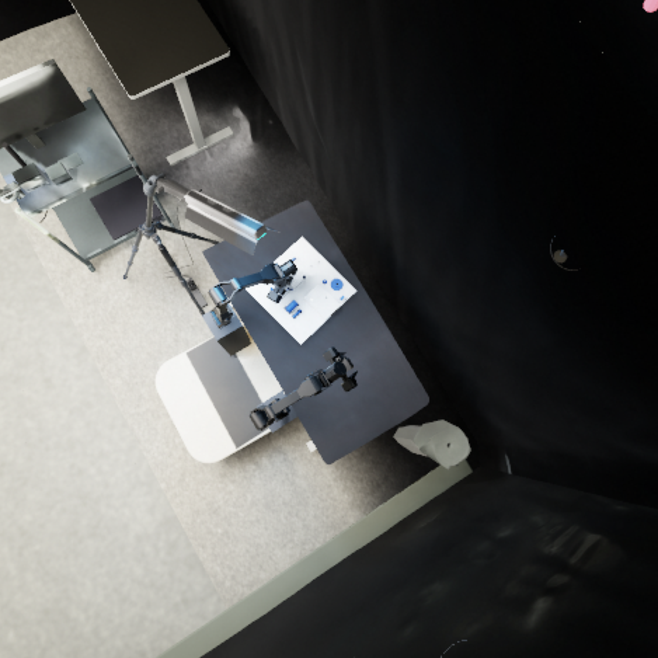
camera-to-point (323, 230) distance	2.40 metres
lens-to-light stand at pixel (220, 218) distance	1.57 metres
foreground pick, point (169, 488) vs the table at pixel (145, 44)	The table at pixel (145, 44)
depth gap point (125, 396) vs point (125, 82)	0.52 metres
camera-to-point (97, 281) distance	3.13 metres
